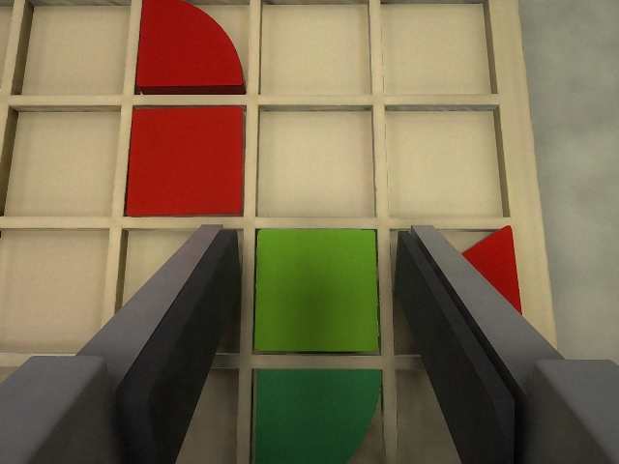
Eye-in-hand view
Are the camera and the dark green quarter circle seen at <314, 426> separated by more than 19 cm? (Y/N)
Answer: N.
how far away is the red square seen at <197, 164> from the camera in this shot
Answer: 8.9 cm.
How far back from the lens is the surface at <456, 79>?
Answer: 9.7 cm.
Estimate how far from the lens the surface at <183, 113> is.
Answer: 9.1 cm.
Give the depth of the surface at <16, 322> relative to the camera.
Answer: 8.8 cm.
